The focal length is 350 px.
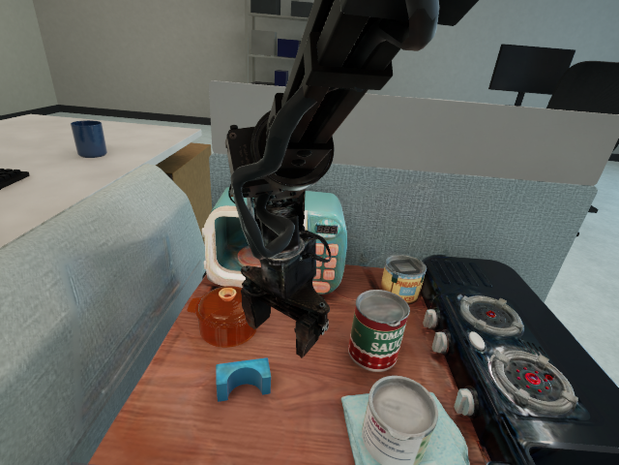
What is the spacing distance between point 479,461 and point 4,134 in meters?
1.60

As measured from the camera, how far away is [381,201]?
2.069 ft

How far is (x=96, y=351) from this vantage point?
18.68 inches

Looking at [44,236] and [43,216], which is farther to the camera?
[43,216]

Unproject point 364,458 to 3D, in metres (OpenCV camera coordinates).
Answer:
(0.055, 0.227, 0.352)

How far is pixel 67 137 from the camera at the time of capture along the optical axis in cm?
123.8

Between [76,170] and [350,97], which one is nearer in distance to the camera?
[350,97]

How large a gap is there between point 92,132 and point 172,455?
3.221 feet

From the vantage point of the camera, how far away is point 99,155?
1058 mm

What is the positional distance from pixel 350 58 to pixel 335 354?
439mm

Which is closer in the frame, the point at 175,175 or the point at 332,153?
the point at 332,153

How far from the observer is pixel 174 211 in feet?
2.34

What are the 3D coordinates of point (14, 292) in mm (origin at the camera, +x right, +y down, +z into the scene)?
(-342, 69, 407)

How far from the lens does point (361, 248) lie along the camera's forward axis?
678 millimetres

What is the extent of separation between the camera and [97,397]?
0.48 meters

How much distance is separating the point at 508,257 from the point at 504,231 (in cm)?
6.0

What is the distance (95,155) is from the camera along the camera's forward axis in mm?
1051
